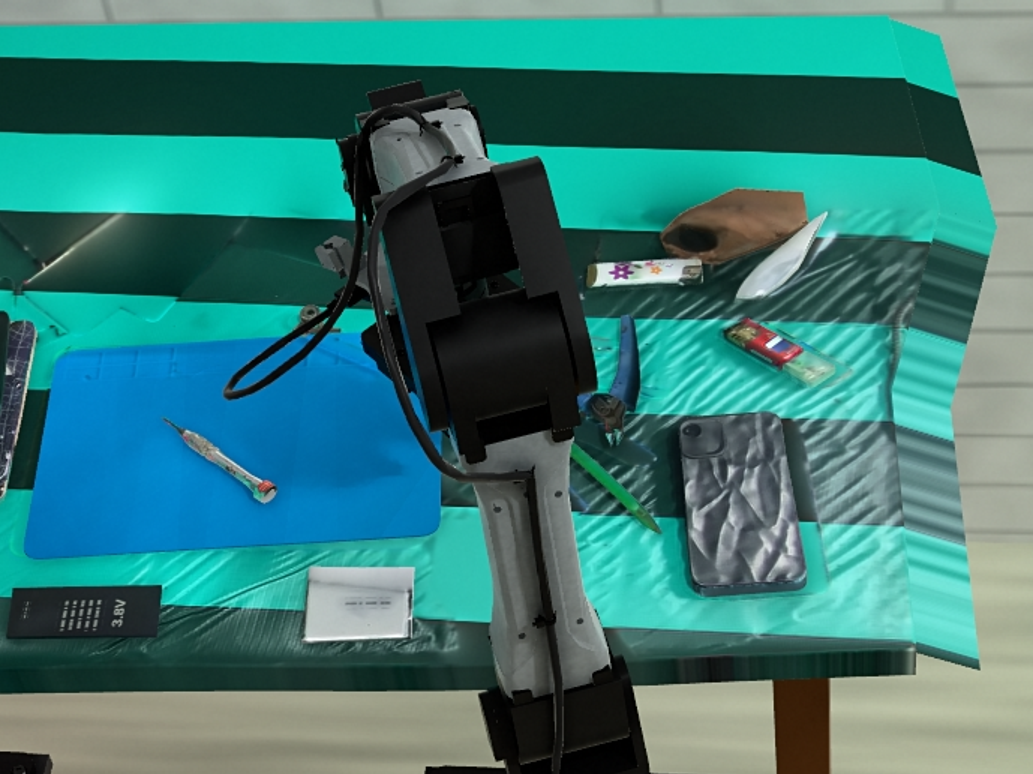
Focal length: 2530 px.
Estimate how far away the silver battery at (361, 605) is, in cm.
172.6
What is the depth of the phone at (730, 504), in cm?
171.8
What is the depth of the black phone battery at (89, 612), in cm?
177.6
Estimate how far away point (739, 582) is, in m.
1.67
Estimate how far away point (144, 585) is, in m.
1.73
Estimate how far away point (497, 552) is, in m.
1.38
